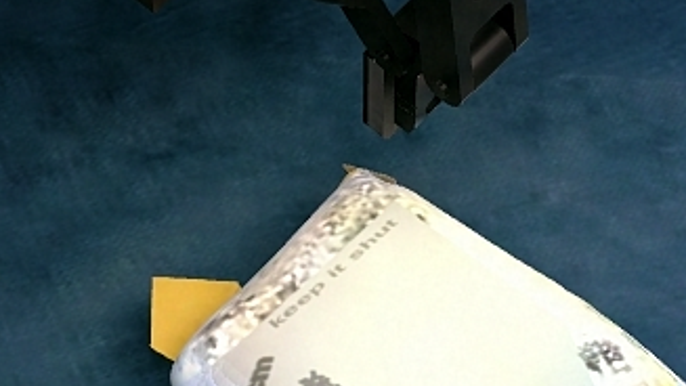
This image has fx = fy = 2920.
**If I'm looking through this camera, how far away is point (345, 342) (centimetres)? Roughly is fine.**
About 84 centimetres

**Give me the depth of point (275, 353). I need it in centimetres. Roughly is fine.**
About 84 centimetres

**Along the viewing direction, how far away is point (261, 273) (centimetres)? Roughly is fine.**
About 85 centimetres

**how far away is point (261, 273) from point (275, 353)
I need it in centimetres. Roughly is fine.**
About 3 centimetres

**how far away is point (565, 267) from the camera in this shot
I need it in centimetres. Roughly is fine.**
About 91 centimetres

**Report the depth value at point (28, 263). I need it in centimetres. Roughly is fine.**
About 91 centimetres

